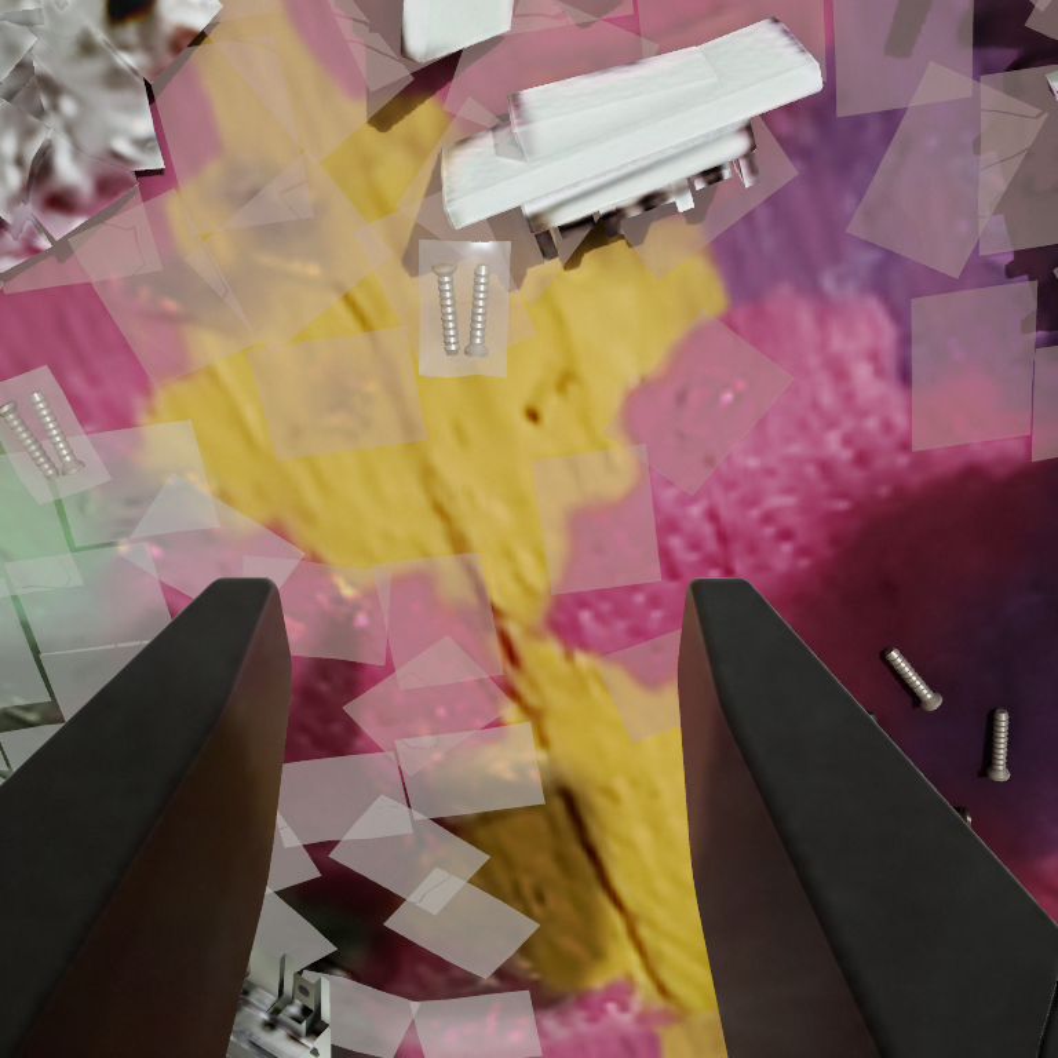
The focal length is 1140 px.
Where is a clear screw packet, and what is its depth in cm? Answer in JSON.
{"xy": [451, 307], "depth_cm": 18.9}
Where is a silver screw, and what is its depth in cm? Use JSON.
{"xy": [926, 699], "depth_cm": 22.2}
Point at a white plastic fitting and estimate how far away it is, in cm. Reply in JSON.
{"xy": [568, 161], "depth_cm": 16.1}
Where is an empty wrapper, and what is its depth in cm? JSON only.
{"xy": [205, 531], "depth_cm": 21.1}
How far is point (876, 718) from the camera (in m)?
0.23
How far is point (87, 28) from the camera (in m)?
0.17
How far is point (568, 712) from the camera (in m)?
0.23
